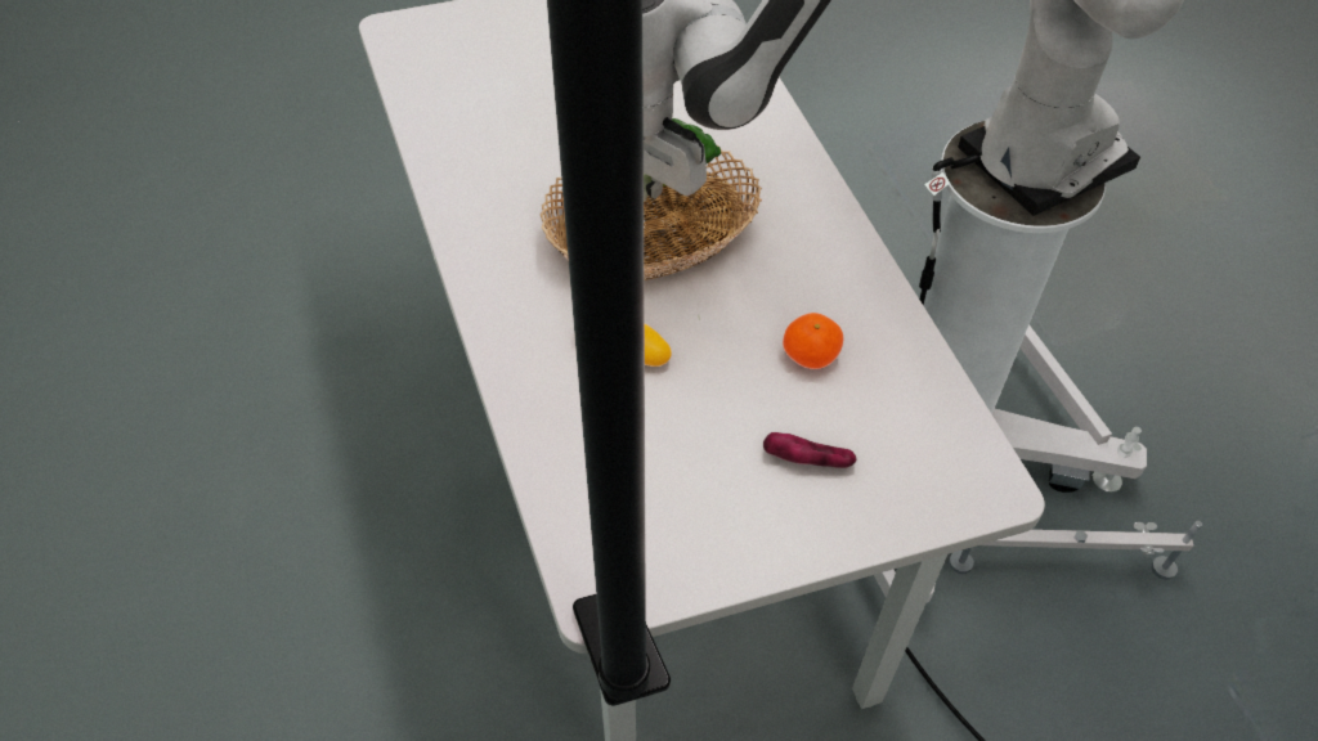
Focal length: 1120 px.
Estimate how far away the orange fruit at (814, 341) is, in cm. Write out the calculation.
Actual size ≈ 7.3 cm
Endpoints: (793, 320), (834, 361)
Size in pixels = √((834 − 793)² + (361 − 320)²) = 58 px
Distance from the camera = focal length × actual size ÷ size in pixels = 1120 × 7.3 ÷ 58 = 141.0 cm
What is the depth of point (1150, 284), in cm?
253.3
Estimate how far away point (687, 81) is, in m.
1.27
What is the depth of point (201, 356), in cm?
238.9
